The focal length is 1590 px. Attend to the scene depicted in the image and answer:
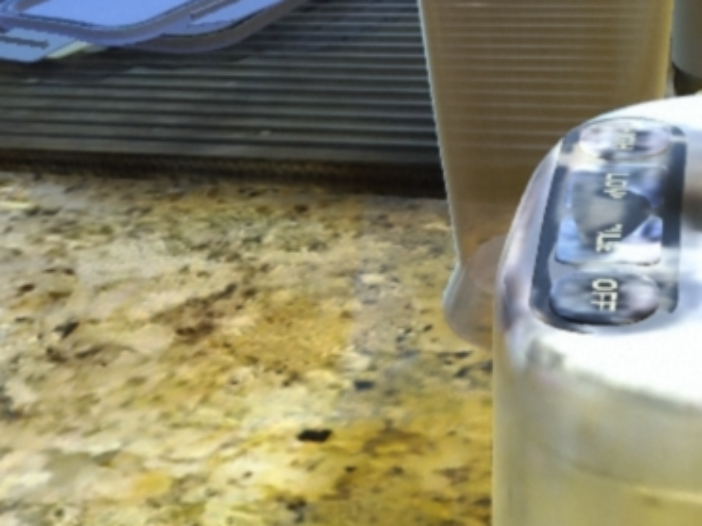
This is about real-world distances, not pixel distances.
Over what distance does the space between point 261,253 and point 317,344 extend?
0.291 ft

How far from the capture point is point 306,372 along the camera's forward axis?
621 mm

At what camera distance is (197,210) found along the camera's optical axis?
763mm

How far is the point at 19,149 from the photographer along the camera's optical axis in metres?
0.81

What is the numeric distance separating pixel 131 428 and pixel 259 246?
15.1cm

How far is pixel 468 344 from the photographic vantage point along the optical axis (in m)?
0.63

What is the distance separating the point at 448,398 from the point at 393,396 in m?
0.02

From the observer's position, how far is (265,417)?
1.951 ft

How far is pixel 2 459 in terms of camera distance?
1.916ft

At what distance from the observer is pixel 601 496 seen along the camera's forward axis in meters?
0.38

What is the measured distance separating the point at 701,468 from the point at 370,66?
1.753 ft

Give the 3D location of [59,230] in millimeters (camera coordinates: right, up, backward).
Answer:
(-138, 15, -754)

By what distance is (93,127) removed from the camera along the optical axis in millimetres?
828

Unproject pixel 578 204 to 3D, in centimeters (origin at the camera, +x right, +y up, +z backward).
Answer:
(6.4, 1.6, -44.3)

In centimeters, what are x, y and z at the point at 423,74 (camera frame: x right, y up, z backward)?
(3.9, 10.1, -85.0)

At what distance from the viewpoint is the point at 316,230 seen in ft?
2.40

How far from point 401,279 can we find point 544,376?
1.007ft

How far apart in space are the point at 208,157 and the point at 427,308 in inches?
6.79
